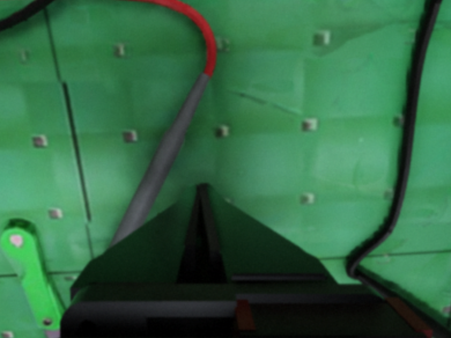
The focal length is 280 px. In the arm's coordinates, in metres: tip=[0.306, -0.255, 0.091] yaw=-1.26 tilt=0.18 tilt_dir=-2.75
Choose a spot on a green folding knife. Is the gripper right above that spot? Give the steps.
Green folding knife: pixel (42, 305)
Spot straight below the gripper: (200, 203)
Error right in the picture: about -0.086 m
Error up in the picture: about -0.058 m
Picture right, in the arm's axes = (cos(yaw), sin(yaw)) = (cos(-1.26), sin(-1.26)) = (0.306, -0.952)
Picture up, in the arm's axes = (-sin(yaw), cos(yaw)) = (0.952, 0.306)
Move = error right * picture right + error up * picture up = -0.086 * (0.306, -0.952) + (-0.058) * (0.952, 0.306) = (-0.082, 0.064) m
Target = tip + move = (0.306, -0.255) + (-0.082, 0.064) = (0.224, -0.191) m
Distance to move = sqrt((-0.082)^2 + 0.064^2) = 0.104 m
Lined up (within 0.02 m)? 0.104 >= 0.02, so no
